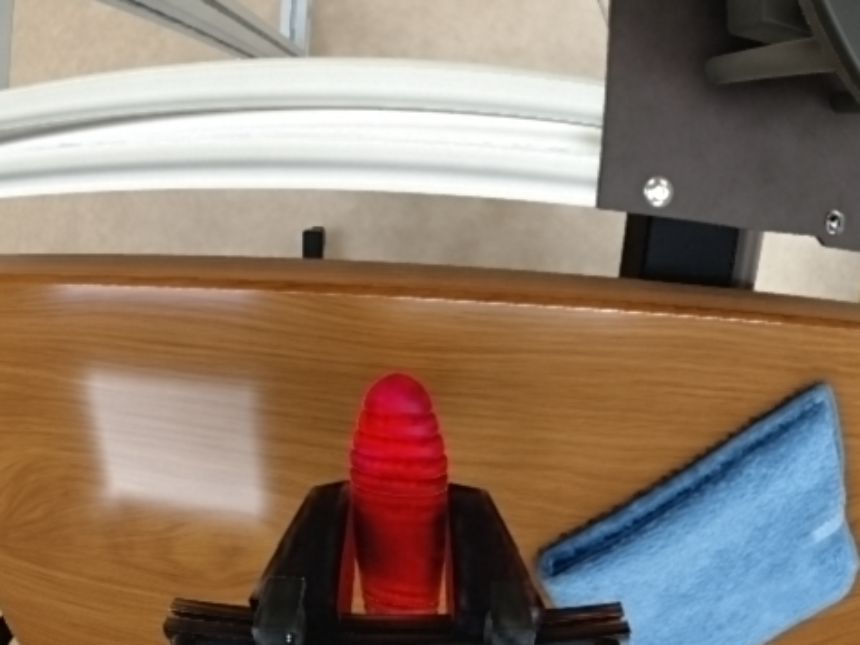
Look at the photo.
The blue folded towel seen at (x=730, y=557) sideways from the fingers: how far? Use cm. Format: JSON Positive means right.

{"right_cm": 14.4}

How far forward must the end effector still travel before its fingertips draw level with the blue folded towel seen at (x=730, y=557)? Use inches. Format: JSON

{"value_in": 1.4}

